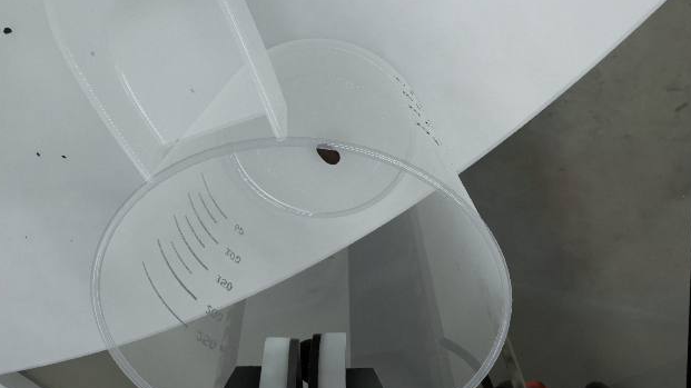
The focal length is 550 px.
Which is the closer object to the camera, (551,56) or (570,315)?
(551,56)

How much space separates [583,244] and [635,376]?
18.14 inches

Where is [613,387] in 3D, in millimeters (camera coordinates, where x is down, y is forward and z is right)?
(481, 1362, 666)

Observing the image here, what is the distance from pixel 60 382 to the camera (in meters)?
1.369

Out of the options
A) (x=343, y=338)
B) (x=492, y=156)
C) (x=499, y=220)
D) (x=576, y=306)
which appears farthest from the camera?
(x=576, y=306)

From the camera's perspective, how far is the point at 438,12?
6.36 inches

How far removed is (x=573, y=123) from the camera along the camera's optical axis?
3.225ft

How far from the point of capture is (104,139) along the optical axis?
184 mm

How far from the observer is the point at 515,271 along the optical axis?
3.828 ft

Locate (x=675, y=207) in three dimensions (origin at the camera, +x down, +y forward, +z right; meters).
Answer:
(0.026, 1.076, 0.649)

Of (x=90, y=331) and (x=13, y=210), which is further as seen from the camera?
(x=90, y=331)

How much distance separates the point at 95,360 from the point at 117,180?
1312 mm

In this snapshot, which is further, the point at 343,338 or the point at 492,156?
the point at 492,156

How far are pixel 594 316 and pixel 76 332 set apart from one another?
4.025 ft

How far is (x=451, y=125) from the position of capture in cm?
18.1

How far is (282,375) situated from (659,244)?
4.005 feet

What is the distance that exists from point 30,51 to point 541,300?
1201 millimetres

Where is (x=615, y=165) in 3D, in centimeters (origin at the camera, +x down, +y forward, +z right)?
(-5.4, 102.7, 50.6)

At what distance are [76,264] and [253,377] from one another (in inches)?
5.65

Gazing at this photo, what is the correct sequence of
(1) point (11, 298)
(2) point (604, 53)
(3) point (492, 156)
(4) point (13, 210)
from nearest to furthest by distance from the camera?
(2) point (604, 53), (4) point (13, 210), (1) point (11, 298), (3) point (492, 156)

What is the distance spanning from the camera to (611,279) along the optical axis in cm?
117.6

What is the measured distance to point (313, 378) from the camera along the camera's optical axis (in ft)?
0.315

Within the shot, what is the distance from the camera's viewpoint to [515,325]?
1.251 m
